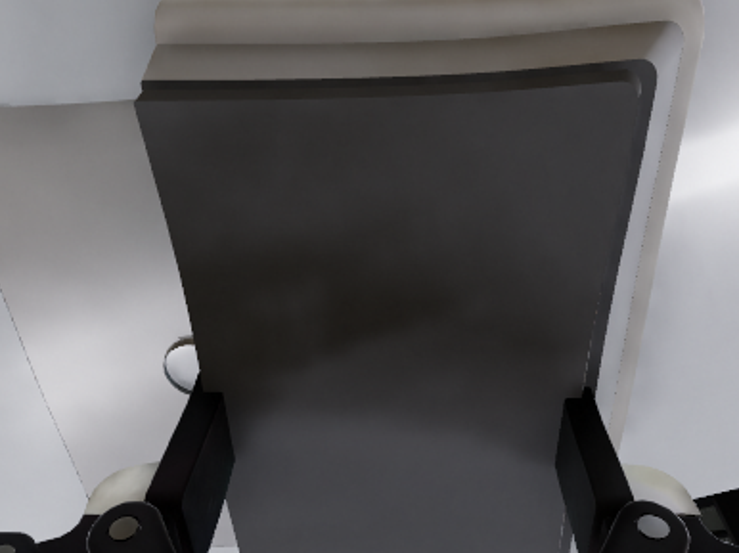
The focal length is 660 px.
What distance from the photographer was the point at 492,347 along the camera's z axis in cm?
13.5

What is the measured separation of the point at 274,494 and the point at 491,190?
0.094m

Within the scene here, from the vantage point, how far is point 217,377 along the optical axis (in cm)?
14.4

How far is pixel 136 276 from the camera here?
0.192 m

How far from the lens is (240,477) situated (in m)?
0.161

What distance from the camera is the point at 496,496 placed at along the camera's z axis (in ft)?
0.521

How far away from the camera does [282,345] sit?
5.44 inches

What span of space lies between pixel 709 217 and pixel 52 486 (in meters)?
0.233

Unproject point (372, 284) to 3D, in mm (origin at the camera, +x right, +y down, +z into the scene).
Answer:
(1, 1, 128)

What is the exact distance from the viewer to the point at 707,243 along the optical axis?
0.182m

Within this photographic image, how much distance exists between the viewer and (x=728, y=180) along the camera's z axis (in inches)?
6.72

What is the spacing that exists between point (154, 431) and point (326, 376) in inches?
4.27

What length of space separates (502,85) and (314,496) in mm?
107

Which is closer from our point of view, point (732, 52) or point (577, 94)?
point (577, 94)

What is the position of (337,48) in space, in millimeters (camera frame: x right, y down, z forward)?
(-5, -40, 115)

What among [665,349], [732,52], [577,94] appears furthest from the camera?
[665,349]

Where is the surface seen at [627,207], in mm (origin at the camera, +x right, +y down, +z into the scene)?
(48, -13, 120)

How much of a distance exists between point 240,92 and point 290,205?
2.1 centimetres

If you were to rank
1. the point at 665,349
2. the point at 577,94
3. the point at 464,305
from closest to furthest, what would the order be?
the point at 577,94 → the point at 464,305 → the point at 665,349

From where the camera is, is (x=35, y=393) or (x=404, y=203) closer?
(x=404, y=203)

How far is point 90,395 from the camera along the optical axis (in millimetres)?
217

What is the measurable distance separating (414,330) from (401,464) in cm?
3.9

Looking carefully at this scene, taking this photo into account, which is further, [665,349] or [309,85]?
[665,349]
